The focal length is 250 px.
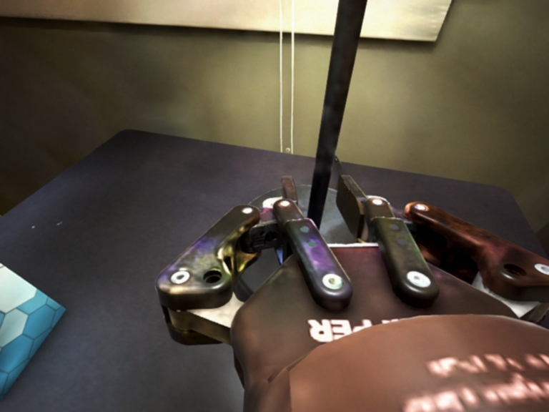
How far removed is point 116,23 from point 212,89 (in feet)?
0.489

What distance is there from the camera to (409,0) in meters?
0.265

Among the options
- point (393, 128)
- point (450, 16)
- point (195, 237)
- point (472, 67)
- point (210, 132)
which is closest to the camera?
point (195, 237)

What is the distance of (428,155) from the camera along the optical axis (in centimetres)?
40.2

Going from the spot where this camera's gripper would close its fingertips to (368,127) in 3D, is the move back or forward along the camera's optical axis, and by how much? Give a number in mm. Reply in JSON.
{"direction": "forward", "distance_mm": 217}

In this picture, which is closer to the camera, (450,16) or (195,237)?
(195,237)

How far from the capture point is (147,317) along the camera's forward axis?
0.173 meters

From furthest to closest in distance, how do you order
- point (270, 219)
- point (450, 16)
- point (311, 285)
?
point (450, 16)
point (270, 219)
point (311, 285)

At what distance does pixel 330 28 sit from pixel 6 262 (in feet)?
1.266

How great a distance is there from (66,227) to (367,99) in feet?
1.264

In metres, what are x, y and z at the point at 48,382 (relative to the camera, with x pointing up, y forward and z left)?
(-0.102, 0.147, 0.131)

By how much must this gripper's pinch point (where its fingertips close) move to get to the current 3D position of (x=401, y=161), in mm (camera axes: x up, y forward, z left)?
(62, 246, -182)

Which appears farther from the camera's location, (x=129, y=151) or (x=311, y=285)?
(x=129, y=151)

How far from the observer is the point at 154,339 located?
16.4cm

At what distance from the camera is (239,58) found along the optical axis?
13.98 inches

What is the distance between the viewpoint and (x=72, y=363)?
6.07 inches

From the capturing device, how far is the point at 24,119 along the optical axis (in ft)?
1.680

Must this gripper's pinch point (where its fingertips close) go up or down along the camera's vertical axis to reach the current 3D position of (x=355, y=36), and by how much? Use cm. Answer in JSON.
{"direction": "up", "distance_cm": 5.0}

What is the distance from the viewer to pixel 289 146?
440 millimetres

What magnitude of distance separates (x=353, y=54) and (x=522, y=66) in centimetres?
35.1

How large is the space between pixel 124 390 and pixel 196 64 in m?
0.387

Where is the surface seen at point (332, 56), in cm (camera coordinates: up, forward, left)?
(5.8, 9.9, -2.3)

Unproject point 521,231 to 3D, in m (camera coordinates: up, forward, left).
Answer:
(-0.023, 0.230, -0.223)

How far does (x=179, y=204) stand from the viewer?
0.250 meters

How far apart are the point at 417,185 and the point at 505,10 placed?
209 millimetres

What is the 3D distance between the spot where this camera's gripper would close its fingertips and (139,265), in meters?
0.150

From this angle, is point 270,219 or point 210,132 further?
point 210,132
